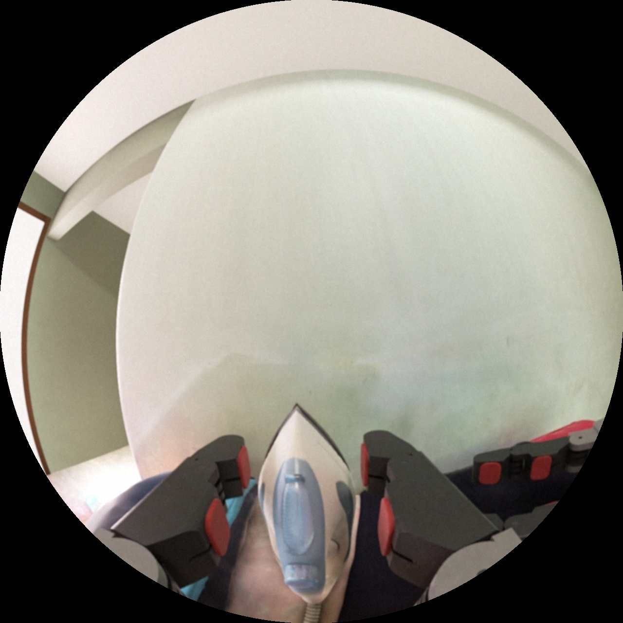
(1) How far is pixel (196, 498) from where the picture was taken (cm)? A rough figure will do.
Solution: It's roughly 7 centimeters from the lens.
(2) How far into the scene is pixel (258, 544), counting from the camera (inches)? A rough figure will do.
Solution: Estimated at 7 inches.
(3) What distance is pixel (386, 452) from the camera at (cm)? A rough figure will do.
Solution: It's roughly 12 centimeters from the lens.
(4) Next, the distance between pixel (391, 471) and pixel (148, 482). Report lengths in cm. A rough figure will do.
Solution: Estimated: 40 centimeters.
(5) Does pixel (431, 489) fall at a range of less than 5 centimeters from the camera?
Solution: Nope.
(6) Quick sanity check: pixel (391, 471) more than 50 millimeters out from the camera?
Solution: Yep.
